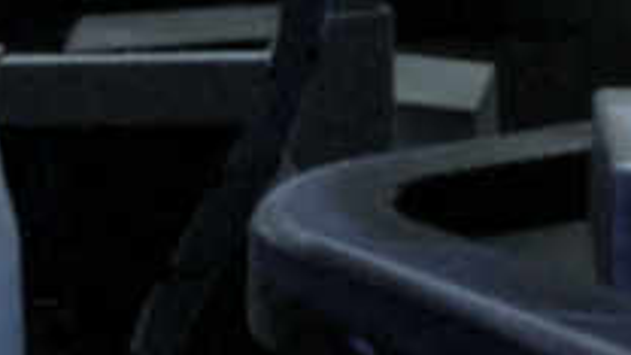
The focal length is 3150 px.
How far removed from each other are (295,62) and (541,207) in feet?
1.086

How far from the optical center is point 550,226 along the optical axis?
1031 millimetres

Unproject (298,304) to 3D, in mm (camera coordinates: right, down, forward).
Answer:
(-5, 38, 932)

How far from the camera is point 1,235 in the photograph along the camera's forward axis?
0.787 metres

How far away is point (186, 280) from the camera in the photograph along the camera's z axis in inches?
28.24

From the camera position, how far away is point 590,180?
100.8 centimetres

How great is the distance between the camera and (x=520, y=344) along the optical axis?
0.851 meters

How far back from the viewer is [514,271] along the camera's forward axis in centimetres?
89.7

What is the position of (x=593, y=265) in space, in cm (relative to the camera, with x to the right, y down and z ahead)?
(8.7, 2.7, 98.6)

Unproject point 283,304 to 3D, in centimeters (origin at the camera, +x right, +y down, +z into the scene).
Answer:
(-1.0, 3.8, 94.0)

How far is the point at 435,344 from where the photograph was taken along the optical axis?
2.889ft

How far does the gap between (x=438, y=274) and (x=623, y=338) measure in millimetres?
77

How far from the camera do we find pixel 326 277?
0.919 metres

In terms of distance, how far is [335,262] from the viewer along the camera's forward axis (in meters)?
0.920
